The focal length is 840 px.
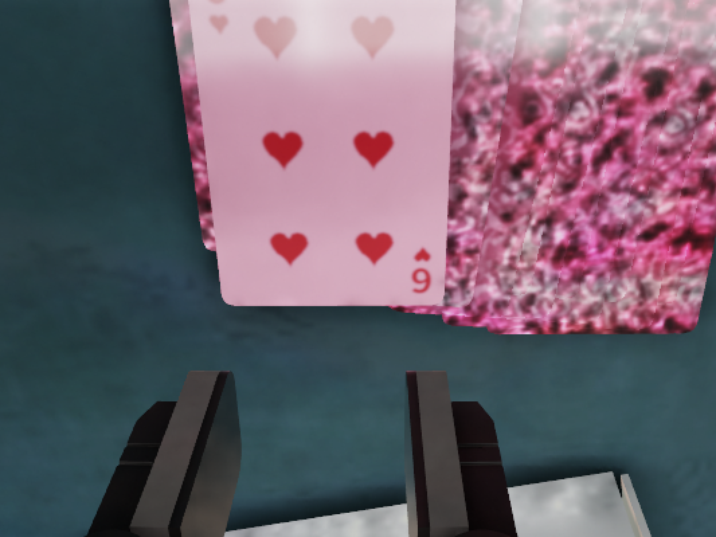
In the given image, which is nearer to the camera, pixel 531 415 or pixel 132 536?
pixel 132 536

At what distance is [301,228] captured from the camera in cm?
20.5

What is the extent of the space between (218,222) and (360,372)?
0.06m

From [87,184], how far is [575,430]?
15.3 centimetres

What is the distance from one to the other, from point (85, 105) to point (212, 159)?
34 mm

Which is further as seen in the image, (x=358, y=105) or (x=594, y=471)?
(x=594, y=471)

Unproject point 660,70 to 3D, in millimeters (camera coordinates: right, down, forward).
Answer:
(69, -45, 190)

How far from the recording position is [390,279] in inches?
8.33

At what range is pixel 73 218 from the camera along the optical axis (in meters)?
0.22

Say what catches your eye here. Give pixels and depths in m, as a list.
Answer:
- pink card (188,54): 0.187 m

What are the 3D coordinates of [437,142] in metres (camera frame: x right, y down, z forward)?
(0.018, -0.029, 0.194)

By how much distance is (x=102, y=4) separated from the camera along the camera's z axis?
0.19 meters

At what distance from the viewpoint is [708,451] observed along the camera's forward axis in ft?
0.82

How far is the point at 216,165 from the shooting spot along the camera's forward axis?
0.20 m

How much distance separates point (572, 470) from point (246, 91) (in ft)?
0.49

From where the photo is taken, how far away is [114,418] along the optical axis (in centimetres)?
24.7

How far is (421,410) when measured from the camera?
129mm
